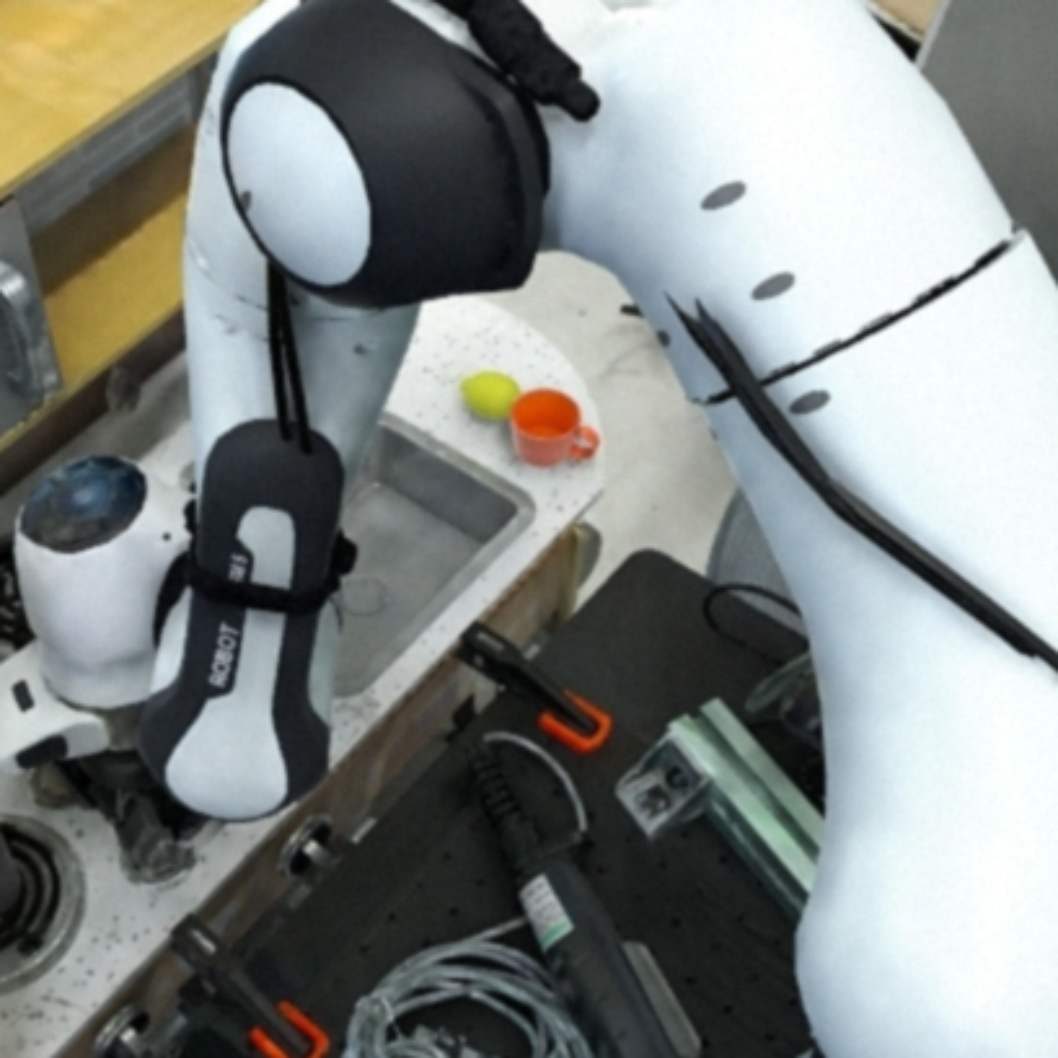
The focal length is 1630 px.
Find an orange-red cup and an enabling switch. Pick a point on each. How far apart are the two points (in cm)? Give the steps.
Orange-red cup: at (552, 433), depth: about 136.5 cm
Enabling switch: at (619, 1030), depth: about 84.7 cm
Difference in the image plane: about 34.6 cm
Depth difference = 136.5 - 84.7 = 51.8 cm
Distance = sqrt(difference in the image plane^2 + depth difference^2) = sqrt(34.6^2 + 51.8^2) = 62.3 cm
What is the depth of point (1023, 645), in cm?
46.1
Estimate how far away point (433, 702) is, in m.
1.27
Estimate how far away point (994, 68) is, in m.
1.33
